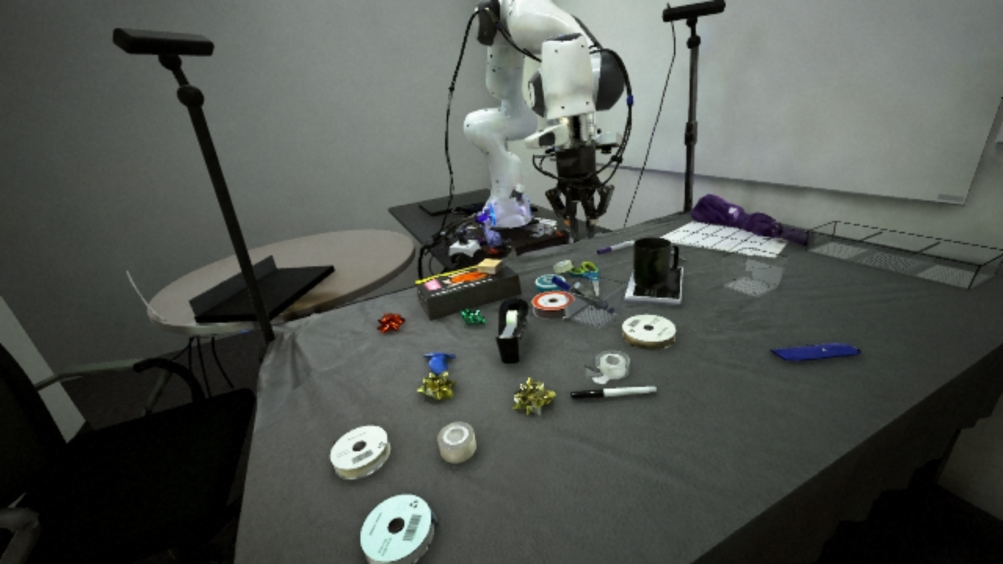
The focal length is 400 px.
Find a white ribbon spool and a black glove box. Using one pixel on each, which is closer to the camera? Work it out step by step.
White ribbon spool: pixel (637, 336), depth ≈ 78.0 cm
Black glove box: pixel (431, 290), depth ≈ 99.5 cm
Depths: 78.0 < 99.5
Closer: white ribbon spool
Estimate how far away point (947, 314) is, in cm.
76.8
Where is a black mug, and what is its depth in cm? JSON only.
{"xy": [657, 257], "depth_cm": 91.3}
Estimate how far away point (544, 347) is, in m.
0.814
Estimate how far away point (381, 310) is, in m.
1.055
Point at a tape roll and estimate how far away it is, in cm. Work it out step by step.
Location: (607, 364)
Opposite edges: (584, 368), (629, 368)
Span in pixels = 629 - 584 = 45 px
Physical span ≈ 7.5 cm
Distance from the camera = focal length × physical span / span in pixels = 400 × 7.5 / 45 = 66.7 cm
